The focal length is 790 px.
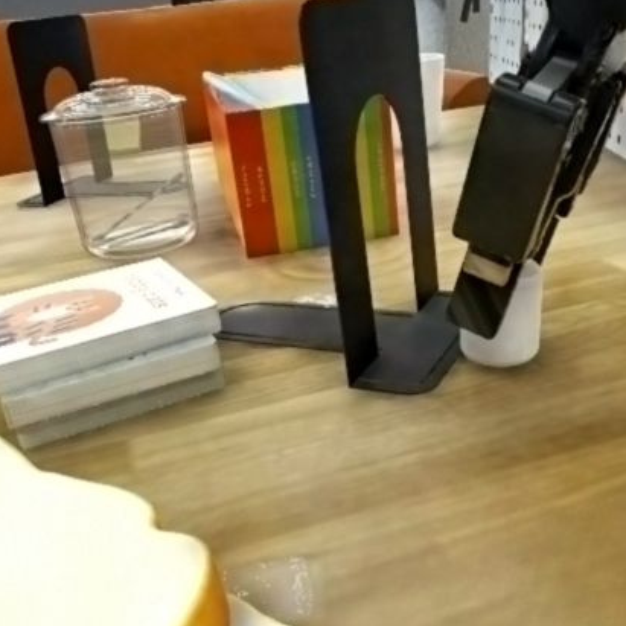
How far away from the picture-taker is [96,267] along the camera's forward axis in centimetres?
55.8

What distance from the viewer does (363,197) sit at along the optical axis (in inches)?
21.00

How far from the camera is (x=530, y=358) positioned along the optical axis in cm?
34.7

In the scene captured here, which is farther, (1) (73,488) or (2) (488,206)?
(2) (488,206)

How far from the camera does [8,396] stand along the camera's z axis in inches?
12.62

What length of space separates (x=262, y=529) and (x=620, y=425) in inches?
5.50

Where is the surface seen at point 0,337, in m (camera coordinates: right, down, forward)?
(-0.132, 0.011, 0.344)

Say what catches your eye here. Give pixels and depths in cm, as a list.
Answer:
- clear jar (146, 160): 54.1 cm
- black bookend (378, 344): 38.0 cm
- clear plastic lid (154, 99): 54.2 cm
- book (186, 358): 34.3 cm

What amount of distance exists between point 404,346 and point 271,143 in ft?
0.641

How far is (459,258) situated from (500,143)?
242mm

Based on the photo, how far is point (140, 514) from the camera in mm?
209

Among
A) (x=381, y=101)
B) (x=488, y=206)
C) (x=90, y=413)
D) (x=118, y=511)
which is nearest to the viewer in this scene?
(x=118, y=511)

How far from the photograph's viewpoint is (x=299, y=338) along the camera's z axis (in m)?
0.396

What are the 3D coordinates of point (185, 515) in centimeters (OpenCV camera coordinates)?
(-4.4, 7.0, 27.4)

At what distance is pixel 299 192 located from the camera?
1.722ft

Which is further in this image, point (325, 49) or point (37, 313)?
point (37, 313)

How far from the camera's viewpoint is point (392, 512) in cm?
26.0

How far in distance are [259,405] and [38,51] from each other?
0.517 m
